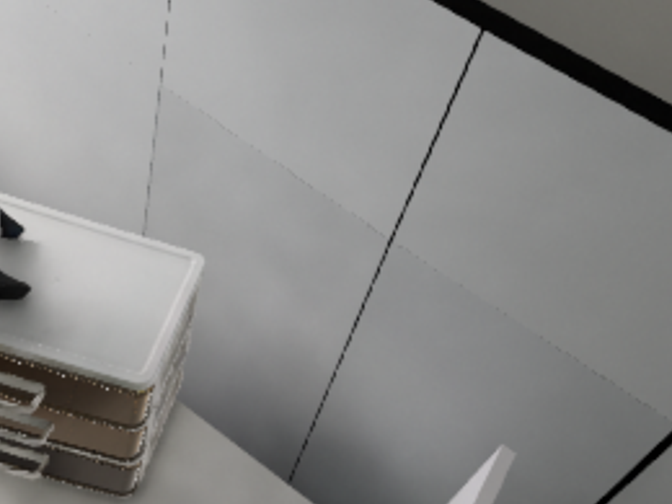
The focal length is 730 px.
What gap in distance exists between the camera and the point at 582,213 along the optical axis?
763 mm

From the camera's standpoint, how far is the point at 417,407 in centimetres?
105.9

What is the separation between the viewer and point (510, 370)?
3.041 feet

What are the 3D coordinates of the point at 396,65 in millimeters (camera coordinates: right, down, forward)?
(69, -205, 800)

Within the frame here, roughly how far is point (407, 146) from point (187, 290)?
365 mm

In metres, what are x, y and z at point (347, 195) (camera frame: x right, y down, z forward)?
(0.017, -0.073, 0.933)

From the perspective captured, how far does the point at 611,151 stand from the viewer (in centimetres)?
71.3

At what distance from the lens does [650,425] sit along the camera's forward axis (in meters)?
0.85

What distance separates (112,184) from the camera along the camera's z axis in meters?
1.22

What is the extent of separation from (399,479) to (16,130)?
89.5cm

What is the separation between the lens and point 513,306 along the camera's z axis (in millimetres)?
874

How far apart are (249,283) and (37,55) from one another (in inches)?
19.48

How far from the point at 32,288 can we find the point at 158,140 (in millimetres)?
291

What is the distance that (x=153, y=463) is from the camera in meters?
1.12

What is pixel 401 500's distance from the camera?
119.5cm

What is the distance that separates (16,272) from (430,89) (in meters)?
0.57

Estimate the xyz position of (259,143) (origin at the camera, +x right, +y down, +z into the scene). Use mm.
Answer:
(-99, -145, 978)
